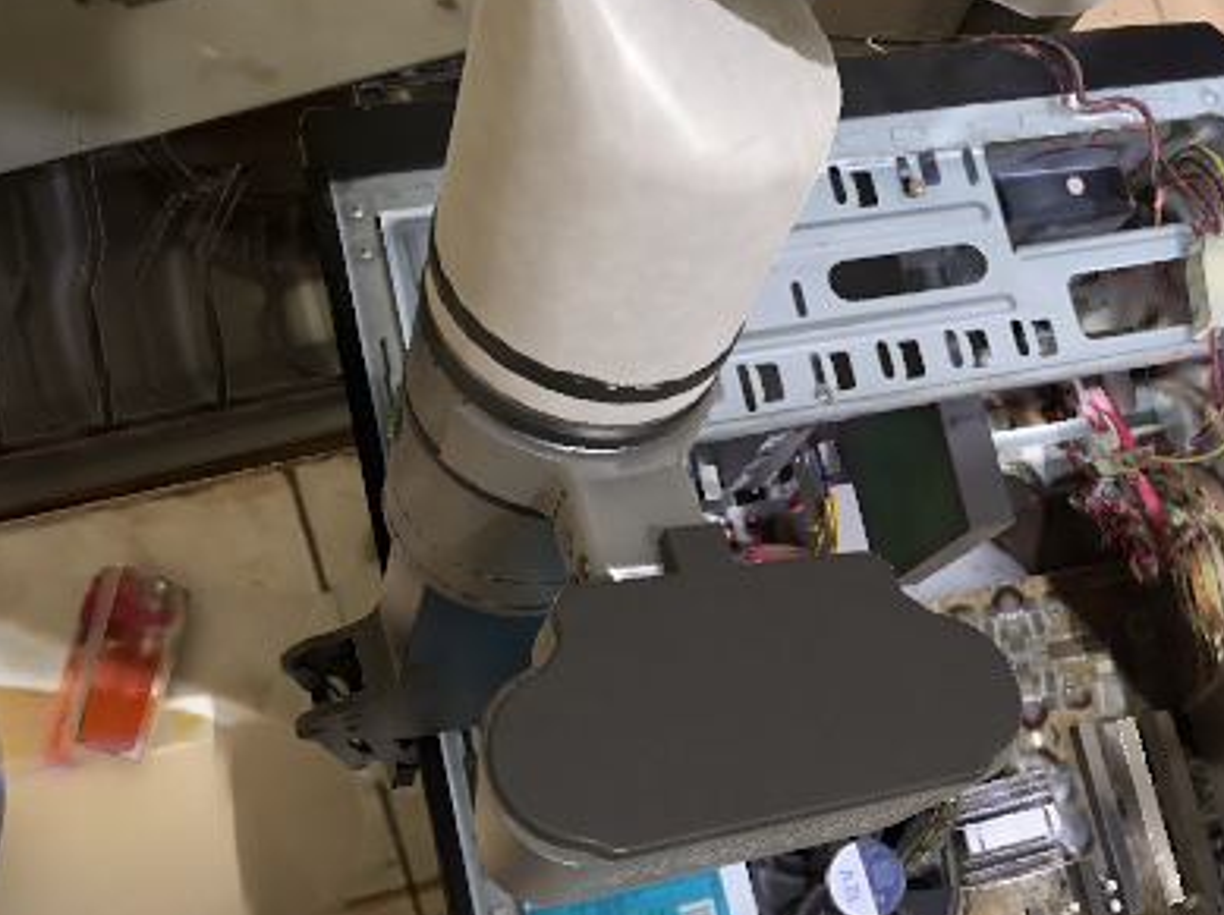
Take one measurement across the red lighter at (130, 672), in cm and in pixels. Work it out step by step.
Physical size ≈ 7.6 cm
Edges: (107, 754), (158, 575)
Size in pixels = √((158 - 107)² + (754 - 575)²) = 186 px
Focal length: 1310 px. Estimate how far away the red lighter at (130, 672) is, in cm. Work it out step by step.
Distance = focal length · physical size / size in pixels = 1310 · 7.6 / 186 = 53.5 cm
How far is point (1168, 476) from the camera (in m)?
0.605
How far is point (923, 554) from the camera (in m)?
0.503
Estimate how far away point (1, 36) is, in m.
0.625
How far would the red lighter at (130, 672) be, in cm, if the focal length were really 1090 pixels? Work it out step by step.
Distance = focal length · physical size / size in pixels = 1090 · 7.6 / 186 = 44.5 cm
